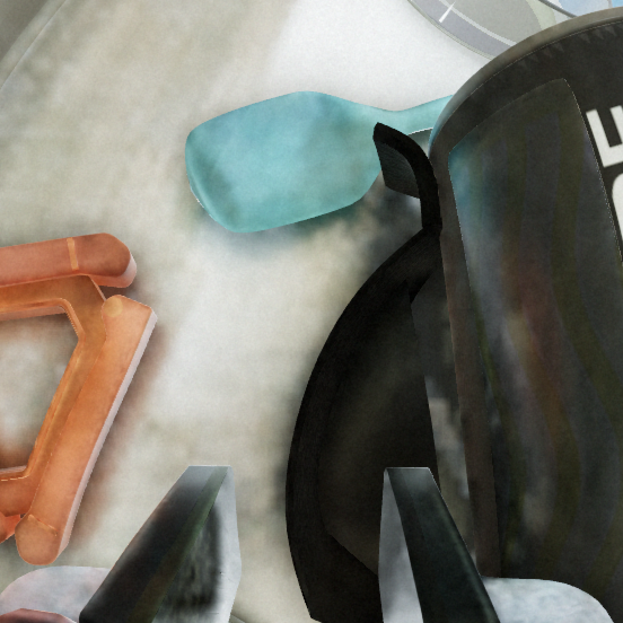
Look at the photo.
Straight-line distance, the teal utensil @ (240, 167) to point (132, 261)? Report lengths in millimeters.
41 millimeters
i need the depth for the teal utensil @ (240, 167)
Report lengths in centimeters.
12 centimeters
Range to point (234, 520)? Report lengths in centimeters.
6 centimeters
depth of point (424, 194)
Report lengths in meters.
0.09 meters
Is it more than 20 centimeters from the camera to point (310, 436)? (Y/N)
N
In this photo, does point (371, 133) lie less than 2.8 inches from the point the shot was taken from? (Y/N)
N
